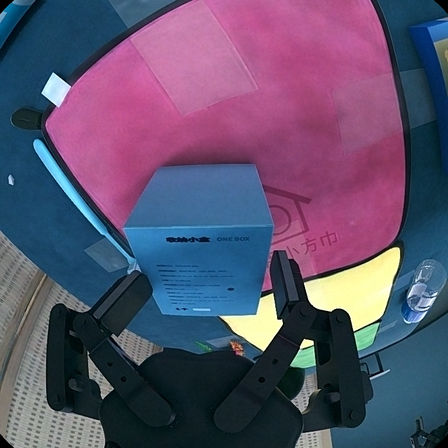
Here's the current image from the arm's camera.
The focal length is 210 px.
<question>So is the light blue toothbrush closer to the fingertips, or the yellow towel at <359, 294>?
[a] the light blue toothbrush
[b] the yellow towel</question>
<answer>[a] the light blue toothbrush</answer>
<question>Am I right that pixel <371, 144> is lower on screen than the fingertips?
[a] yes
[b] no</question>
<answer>[b] no</answer>
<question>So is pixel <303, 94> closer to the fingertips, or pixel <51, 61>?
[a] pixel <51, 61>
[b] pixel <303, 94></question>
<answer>[b] pixel <303, 94></answer>
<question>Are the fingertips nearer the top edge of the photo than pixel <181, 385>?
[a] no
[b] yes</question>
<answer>[b] yes</answer>
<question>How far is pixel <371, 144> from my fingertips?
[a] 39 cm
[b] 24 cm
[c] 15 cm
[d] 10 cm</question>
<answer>[c] 15 cm</answer>
